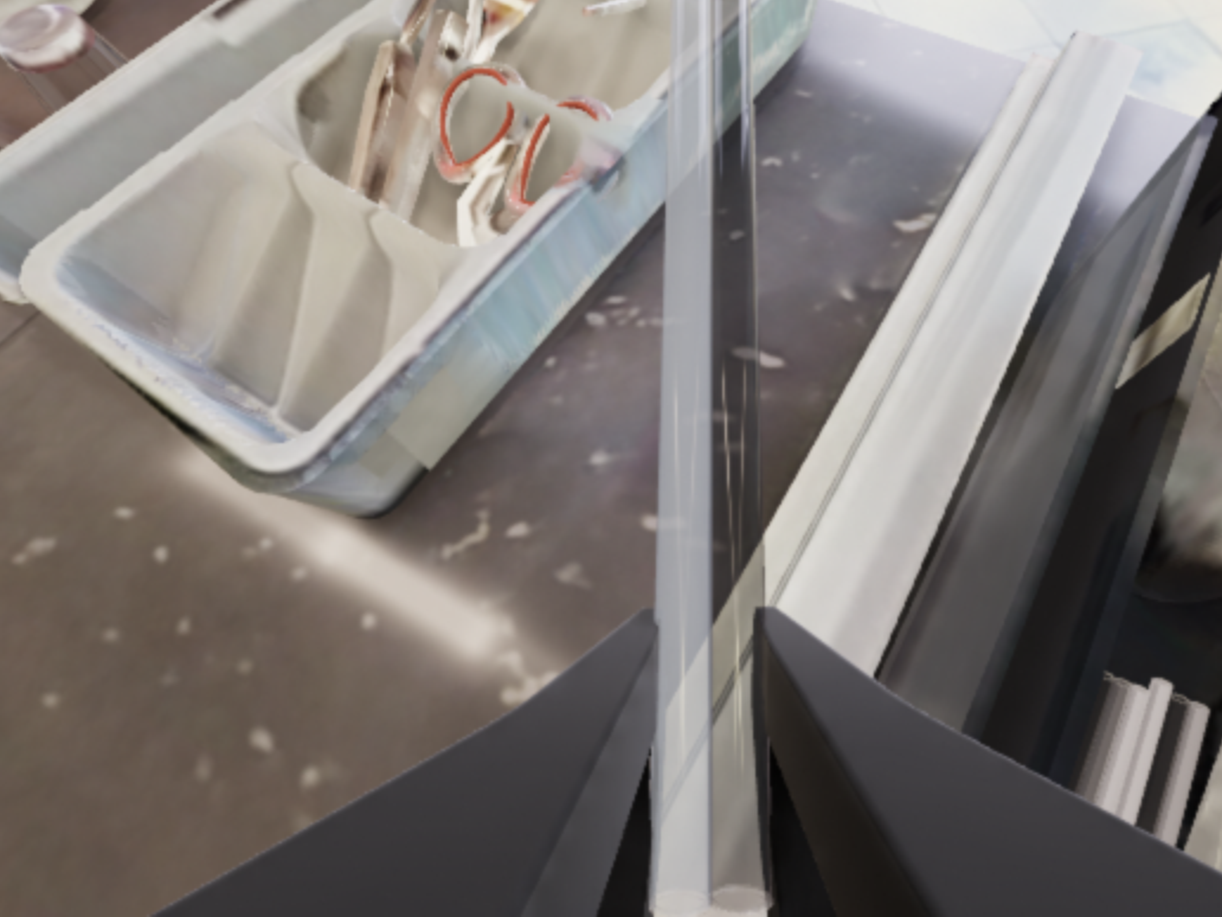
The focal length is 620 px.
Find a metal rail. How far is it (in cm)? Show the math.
Position in the image: (905, 453)
Edges: (916, 323), (1008, 364)
Size in pixels = √((1008 - 916)² + (364 - 323)²) = 101 px
Physical size ≈ 4.1 cm
Distance from the camera = focal length × physical size / size in pixels = 620 × 4.1 / 101 = 25.2 cm
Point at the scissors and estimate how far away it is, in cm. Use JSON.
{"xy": [481, 190], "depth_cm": 27.5}
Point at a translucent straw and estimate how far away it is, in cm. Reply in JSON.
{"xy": [673, 603], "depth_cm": 6.4}
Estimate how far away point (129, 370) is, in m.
0.220
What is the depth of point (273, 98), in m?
0.283
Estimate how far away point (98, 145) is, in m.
0.300
